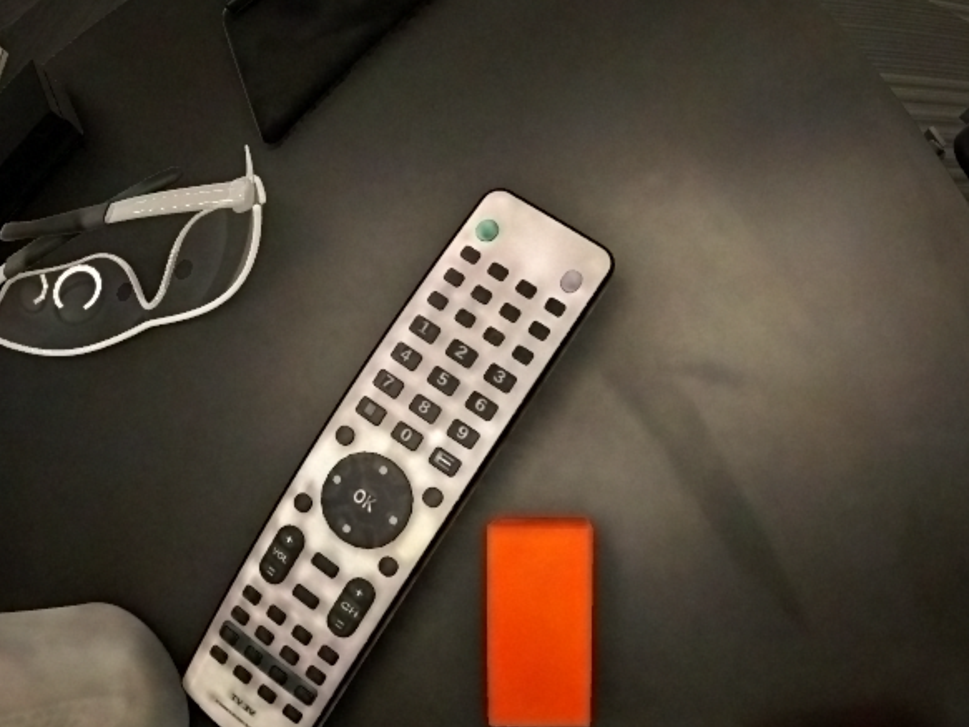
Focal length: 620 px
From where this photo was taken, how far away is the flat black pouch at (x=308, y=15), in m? 0.211 meters.
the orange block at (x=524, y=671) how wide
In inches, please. 1.2 inches.
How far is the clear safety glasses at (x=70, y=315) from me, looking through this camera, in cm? 20.1 centimeters.
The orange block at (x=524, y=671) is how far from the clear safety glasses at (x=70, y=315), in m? 0.226 meters.
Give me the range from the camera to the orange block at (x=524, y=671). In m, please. 0.164 meters.
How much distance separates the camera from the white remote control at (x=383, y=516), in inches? 7.0 inches.
